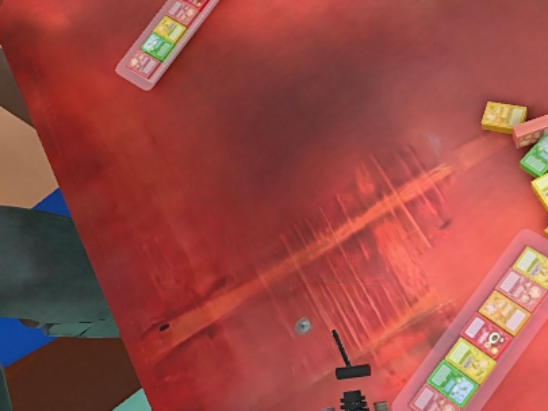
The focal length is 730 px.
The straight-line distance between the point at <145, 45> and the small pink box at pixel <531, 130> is 308 mm.
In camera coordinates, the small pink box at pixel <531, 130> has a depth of 452 mm.
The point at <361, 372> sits 224 mm from the camera.
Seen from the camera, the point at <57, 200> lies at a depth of 918 mm.
